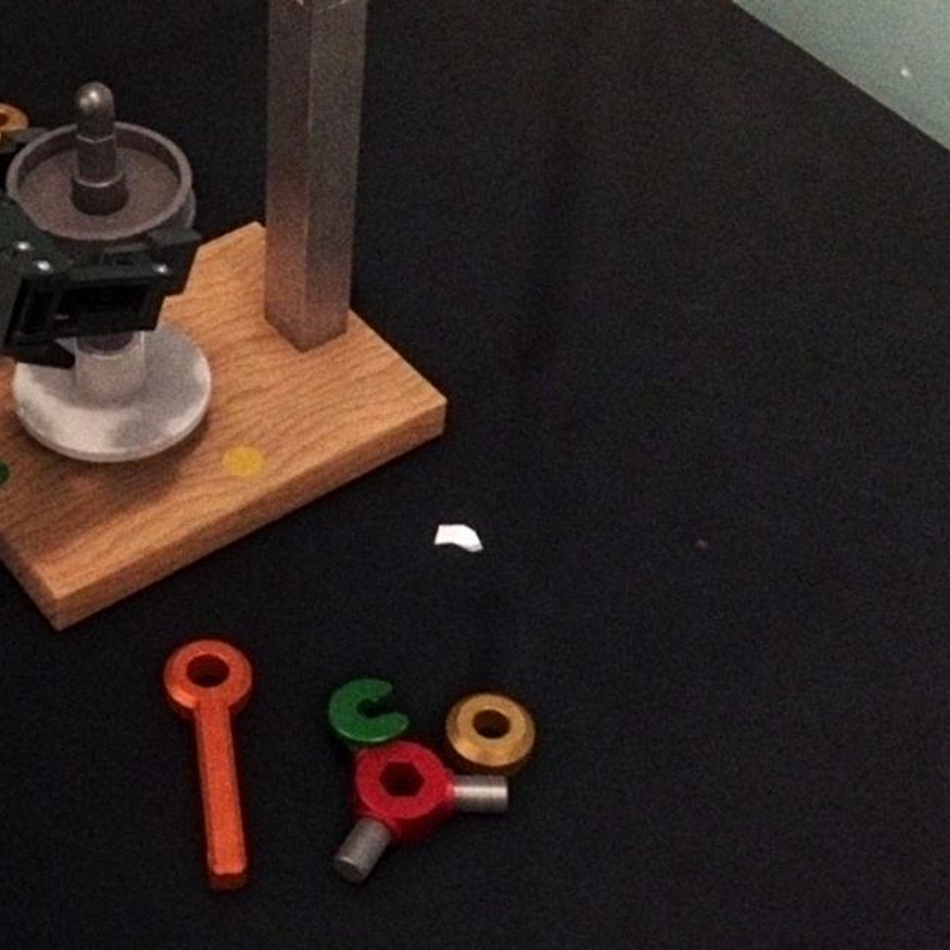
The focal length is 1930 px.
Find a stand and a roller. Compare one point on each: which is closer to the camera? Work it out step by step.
Stand: at (43, 486), depth: about 61.5 cm
Roller: at (462, 750), depth: about 55.4 cm
Comparison: 55.4 < 61.5
Closer: roller
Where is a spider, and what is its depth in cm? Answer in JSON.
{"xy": [391, 817], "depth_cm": 53.6}
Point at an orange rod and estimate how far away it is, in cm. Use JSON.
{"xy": [227, 843], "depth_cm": 53.2}
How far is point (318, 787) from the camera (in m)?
0.559
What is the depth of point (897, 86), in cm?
78.3
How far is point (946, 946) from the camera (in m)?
0.522
